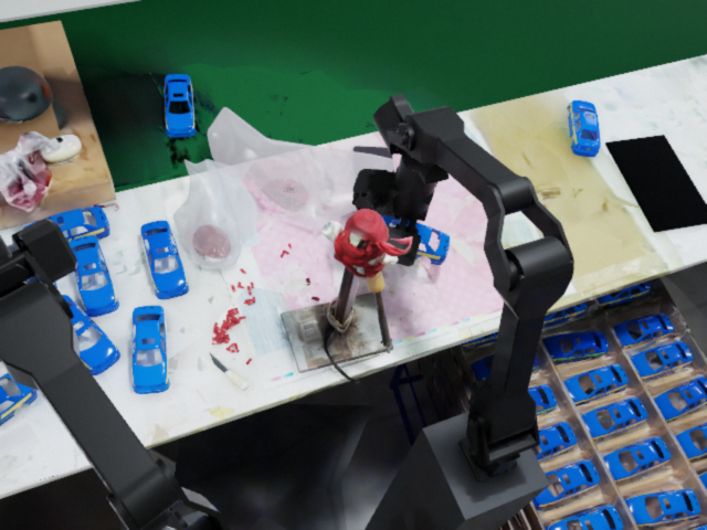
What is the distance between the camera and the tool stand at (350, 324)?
~118.9 cm
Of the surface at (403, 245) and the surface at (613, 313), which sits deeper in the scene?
The surface at (613, 313)
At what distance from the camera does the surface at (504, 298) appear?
~86.5 cm
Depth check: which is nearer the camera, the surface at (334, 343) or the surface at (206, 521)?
The surface at (206, 521)
